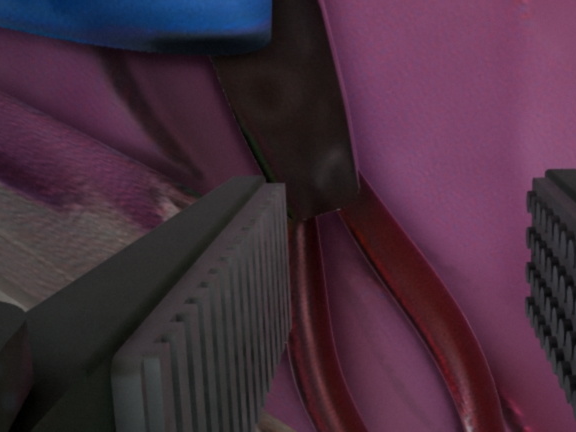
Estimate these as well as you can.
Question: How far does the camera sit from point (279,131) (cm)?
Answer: About 20.2 centimetres

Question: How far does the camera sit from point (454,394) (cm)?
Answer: About 22.8 centimetres

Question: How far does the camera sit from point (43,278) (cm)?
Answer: About 14.3 centimetres

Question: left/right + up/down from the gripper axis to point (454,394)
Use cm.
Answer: Right 1.5 centimetres, down 6.5 centimetres

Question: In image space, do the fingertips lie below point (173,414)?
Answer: No

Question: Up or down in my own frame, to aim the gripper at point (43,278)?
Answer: Down

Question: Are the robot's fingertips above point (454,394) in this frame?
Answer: Yes

